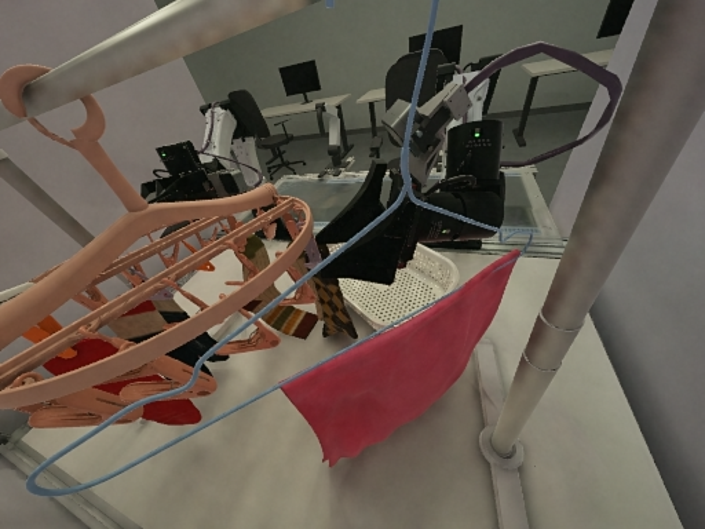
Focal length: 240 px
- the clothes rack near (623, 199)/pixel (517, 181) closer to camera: clothes rack near (623, 199)
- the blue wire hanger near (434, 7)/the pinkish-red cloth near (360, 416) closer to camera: blue wire hanger
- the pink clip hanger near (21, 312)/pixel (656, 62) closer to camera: pixel (656, 62)
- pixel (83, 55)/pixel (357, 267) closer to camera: pixel (83, 55)
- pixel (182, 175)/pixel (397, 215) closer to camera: pixel (397, 215)
